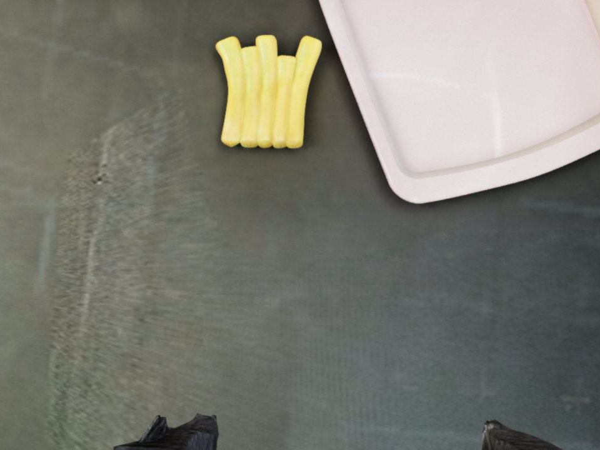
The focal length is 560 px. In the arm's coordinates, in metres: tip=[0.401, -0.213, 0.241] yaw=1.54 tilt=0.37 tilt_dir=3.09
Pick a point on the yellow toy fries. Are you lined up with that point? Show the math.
Yellow toy fries: at (255, 105)
Going straight down, the gripper lands at: (333, 352)
Error right in the picture ≈ -0.046 m
Error up in the picture ≈ 0.125 m
Picture right, in the arm's axes = (cos(yaw), sin(yaw)) = (cos(1.54), sin(1.54)) = (0.031, 1.000)
Picture up, in the arm's axes = (-sin(yaw), cos(yaw)) = (-1.000, 0.031)
Move = error right · picture right + error up · picture up = -0.046 · (0.031, 1.000) + 0.125 · (-1.000, 0.031) = (-0.126, -0.042) m
Target = tip + move = (0.401, -0.213) + (-0.126, -0.042) = (0.275, -0.255) m
Length of the move = √((-0.126)² + (-0.042)²) = 0.133 m
Lined up (within 0.02 m)? 0.133 ≥ 0.02, so no
